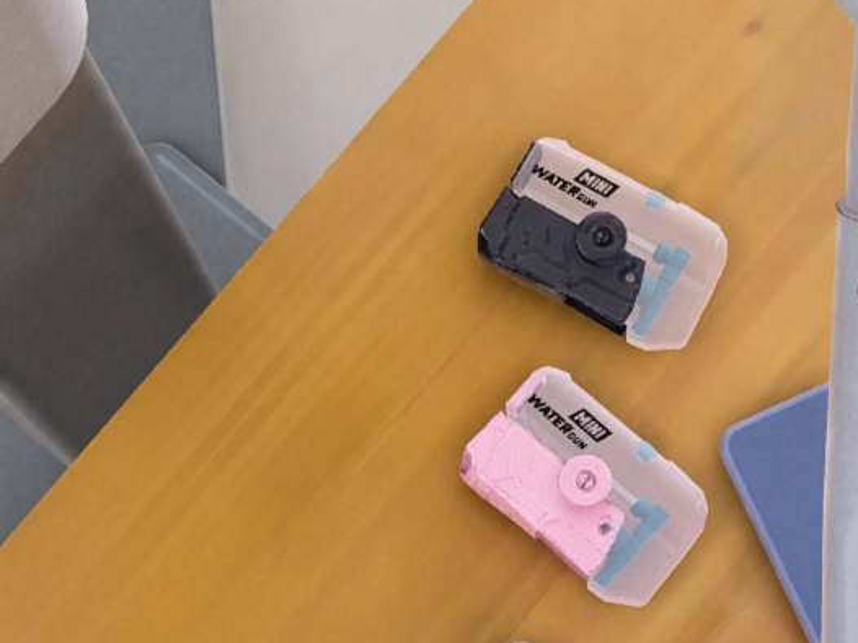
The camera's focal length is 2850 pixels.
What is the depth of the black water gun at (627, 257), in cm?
116.2
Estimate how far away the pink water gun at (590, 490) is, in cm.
113.3
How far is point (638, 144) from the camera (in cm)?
119.2
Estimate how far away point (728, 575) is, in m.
1.152
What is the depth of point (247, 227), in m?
1.797
